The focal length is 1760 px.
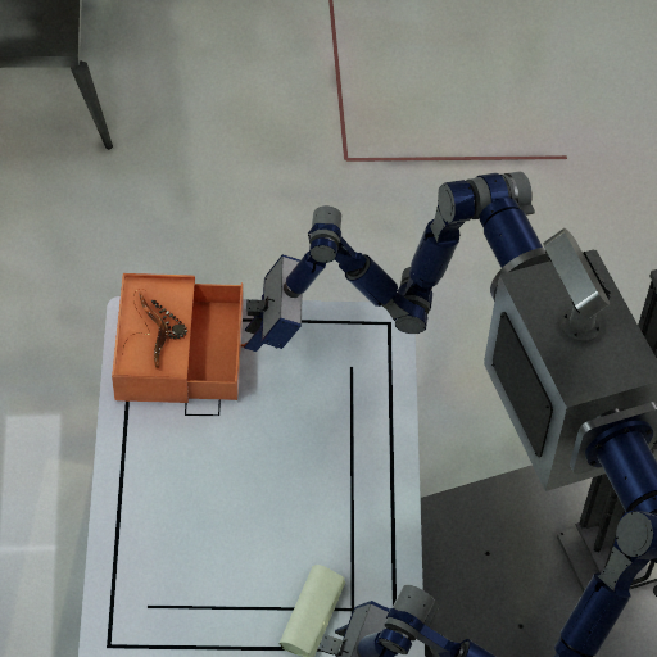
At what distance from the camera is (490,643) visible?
3.579 metres

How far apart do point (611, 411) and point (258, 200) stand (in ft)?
6.562

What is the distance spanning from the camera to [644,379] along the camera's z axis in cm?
284.3

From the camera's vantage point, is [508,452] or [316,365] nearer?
[316,365]

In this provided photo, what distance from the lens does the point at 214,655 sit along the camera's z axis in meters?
3.091

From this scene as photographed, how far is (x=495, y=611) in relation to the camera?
362.1 centimetres

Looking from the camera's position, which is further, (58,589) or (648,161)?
(648,161)

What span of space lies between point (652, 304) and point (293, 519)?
768 mm

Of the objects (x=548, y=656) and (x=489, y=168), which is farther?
(x=489, y=168)

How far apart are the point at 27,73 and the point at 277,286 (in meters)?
1.916

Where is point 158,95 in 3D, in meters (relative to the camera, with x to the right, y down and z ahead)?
(-0.473, -0.648, 4.904)

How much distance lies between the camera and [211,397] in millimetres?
3386

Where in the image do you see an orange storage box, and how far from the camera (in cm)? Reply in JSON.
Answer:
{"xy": [204, 307], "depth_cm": 351.6}

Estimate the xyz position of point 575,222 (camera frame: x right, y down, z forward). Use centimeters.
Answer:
(65.7, -28.1, 468.4)

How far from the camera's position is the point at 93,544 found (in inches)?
126.37

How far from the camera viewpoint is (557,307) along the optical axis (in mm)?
2921

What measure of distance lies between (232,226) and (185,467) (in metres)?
1.434

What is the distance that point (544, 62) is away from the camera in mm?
5022

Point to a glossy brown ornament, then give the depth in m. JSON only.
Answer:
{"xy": [158, 318], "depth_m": 3.387}
